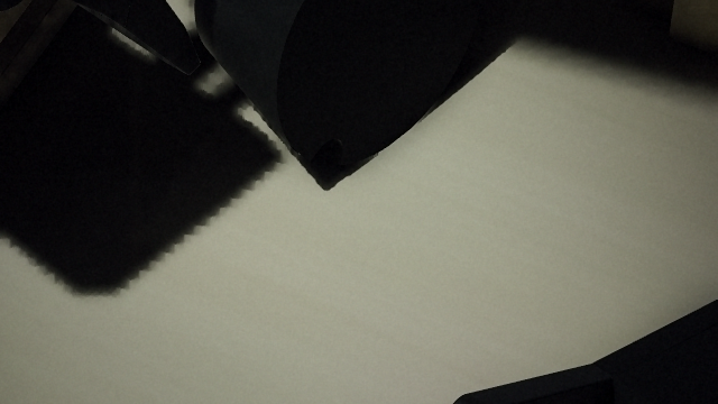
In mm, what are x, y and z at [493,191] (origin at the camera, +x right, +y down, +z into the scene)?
(30, -2, 641)

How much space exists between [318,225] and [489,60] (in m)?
0.061

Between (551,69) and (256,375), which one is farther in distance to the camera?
(551,69)

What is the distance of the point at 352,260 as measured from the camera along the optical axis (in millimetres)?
630

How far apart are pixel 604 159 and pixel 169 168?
9.9cm

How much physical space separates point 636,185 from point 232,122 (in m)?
0.094

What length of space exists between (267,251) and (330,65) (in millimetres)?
45

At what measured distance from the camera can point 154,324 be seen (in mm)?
621

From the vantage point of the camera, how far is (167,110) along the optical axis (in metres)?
0.654

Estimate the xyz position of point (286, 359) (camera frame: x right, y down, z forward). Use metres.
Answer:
(-0.016, 0.034, 0.616)

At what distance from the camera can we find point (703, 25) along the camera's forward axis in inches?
25.84

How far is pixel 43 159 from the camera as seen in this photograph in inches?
25.42

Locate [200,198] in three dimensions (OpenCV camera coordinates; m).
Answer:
(-0.036, -0.001, 0.640)

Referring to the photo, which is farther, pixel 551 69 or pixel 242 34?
pixel 551 69

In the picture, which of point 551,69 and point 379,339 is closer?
point 379,339

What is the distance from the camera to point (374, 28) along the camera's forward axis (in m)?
0.624

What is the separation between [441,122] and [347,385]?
7.3 cm

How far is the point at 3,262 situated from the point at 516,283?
4.48 inches

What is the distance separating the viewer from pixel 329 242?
0.633 metres

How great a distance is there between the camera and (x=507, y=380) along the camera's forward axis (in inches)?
24.13

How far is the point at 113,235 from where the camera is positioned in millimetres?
634
